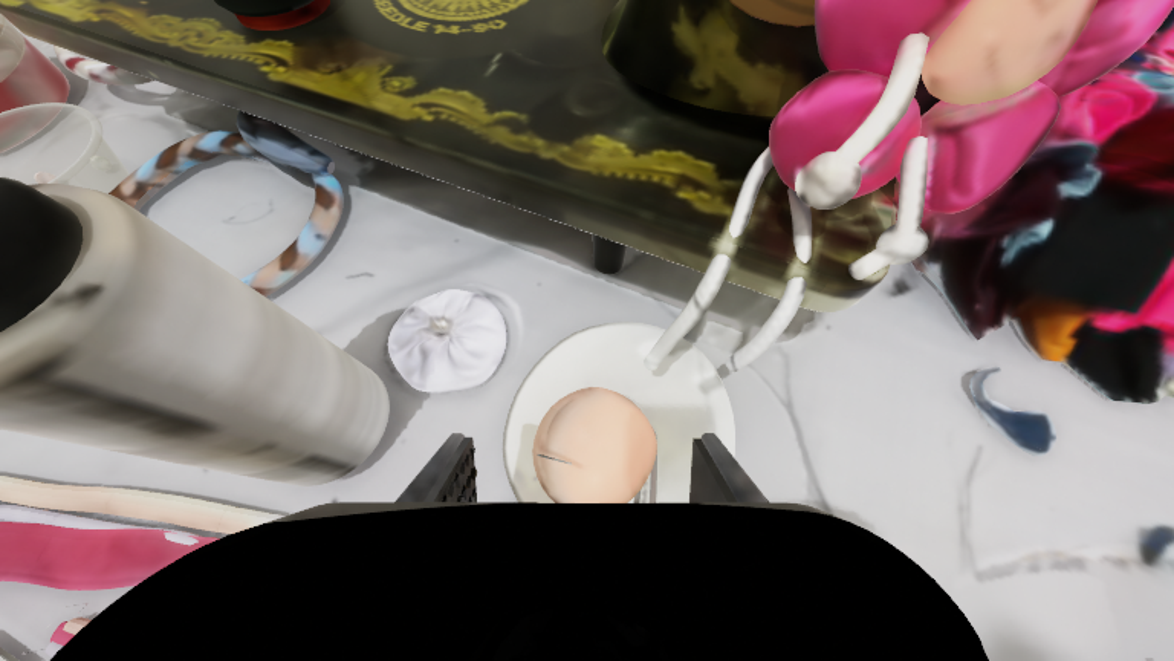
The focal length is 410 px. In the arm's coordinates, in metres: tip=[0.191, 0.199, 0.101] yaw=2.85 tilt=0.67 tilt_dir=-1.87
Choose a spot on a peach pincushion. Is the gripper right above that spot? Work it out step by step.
Peach pincushion: pixel (609, 467)
Going straight down, the gripper lands at: (583, 486)
Error right in the picture ≈ 0.009 m
Error up in the picture ≈ 0.006 m
Picture right, in the arm's axes = (cos(yaw), sin(yaw)) = (cos(2.85), sin(2.85)) = (-0.958, 0.287)
Picture up, in the arm's axes = (-sin(yaw), cos(yaw)) = (-0.287, -0.958)
Move = error right * picture right + error up * picture up = 0.009 * (-0.958, 0.287) + 0.006 * (-0.287, -0.958) = (-0.010, -0.003) m
New position = tip + move = (0.191, 0.199) + (-0.010, -0.003) = (0.181, 0.196) m
Length of the move = sqrt((-0.010)^2 + (-0.003)^2) = 0.010 m
Lined up (within 0.02 m)? 0.010 < 0.02, so yes
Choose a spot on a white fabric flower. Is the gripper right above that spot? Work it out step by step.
White fabric flower: pixel (451, 334)
Going straight down, the gripper lands at: (583, 486)
Error right in the picture ≈ -0.058 m
Error up in the picture ≈ 0.064 m
Picture right, in the arm's axes = (cos(yaw), sin(yaw)) = (cos(2.85), sin(2.85)) = (-0.958, 0.287)
Picture up, in the arm's axes = (-sin(yaw), cos(yaw)) = (-0.287, -0.958)
Move = error right * picture right + error up * picture up = -0.058 * (-0.958, 0.287) + 0.064 * (-0.287, -0.958) = (0.037, -0.078) m
New position = tip + move = (0.191, 0.199) + (0.037, -0.078) = (0.228, 0.121) m
Length of the move = sqrt(0.037^2 + (-0.078)^2) = 0.086 m
Lined up (within 0.02 m)? 0.086 >= 0.02, so no
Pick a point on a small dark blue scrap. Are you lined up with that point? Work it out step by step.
Small dark blue scrap: pixel (1037, 435)
Going straight down, the gripper lands at: (583, 486)
Error right in the picture ≈ 0.178 m
Error up in the picture ≈ 0.021 m
Picture right, in the arm's axes = (cos(yaw), sin(yaw)) = (cos(2.85), sin(2.85)) = (-0.958, 0.287)
Picture up, in the arm's axes = (-sin(yaw), cos(yaw)) = (-0.287, -0.958)
Move = error right * picture right + error up * picture up = 0.178 * (-0.958, 0.287) + 0.021 * (-0.287, -0.958) = (-0.177, 0.031) m
New position = tip + move = (0.191, 0.199) + (-0.177, 0.031) = (0.014, 0.230) m
Length of the move = sqrt((-0.177)^2 + 0.031^2) = 0.180 m
Lined up (within 0.02 m)? 0.180 >= 0.02, so no
